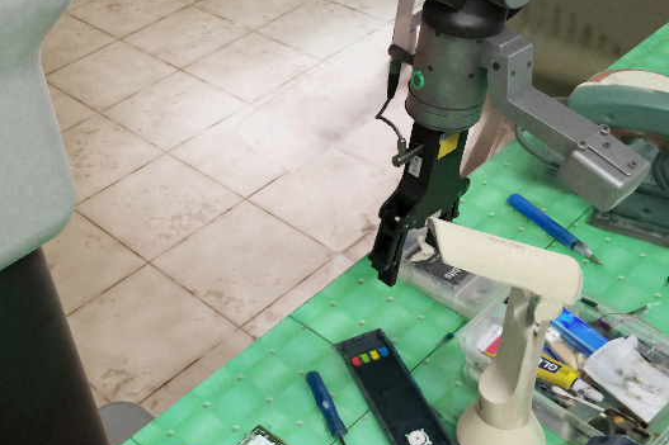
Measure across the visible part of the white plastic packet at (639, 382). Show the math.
Actual size ≈ 6.5 cm
Edge pixels: (603, 346), (663, 406)
Size in pixels = √((663 − 603)² + (406 − 346)²) = 85 px
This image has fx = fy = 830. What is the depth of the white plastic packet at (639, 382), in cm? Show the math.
Depth = focal length × actual size / size in pixels = 830 × 6.5 / 85 = 63.5 cm
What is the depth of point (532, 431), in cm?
61.7
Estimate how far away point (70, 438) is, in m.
0.74
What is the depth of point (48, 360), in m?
0.67
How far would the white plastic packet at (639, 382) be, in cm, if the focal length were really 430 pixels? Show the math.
Depth = focal length × actual size / size in pixels = 430 × 6.5 / 85 = 32.9 cm
